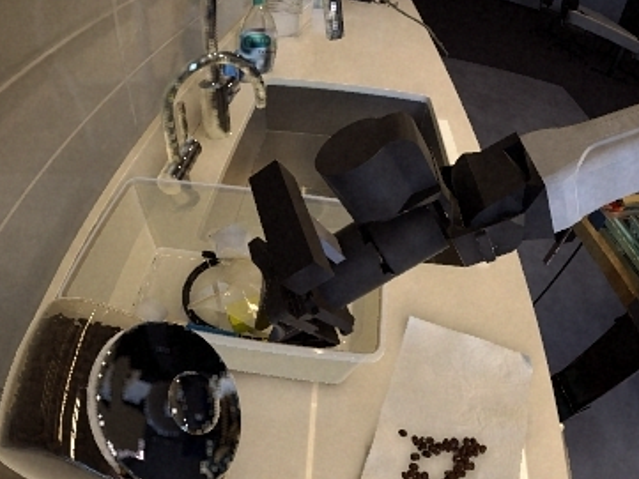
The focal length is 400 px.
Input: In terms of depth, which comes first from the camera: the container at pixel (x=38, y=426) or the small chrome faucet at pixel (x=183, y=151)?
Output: The container.
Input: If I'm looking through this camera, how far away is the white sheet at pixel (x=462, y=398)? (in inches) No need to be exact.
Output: About 16 inches.
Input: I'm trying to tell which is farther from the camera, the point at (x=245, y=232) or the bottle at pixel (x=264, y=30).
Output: The bottle at pixel (x=264, y=30).
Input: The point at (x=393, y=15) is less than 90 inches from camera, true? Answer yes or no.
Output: Yes.
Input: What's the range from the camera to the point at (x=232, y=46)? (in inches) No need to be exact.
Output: About 35 inches.
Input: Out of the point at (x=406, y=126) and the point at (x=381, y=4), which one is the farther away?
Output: The point at (x=381, y=4).
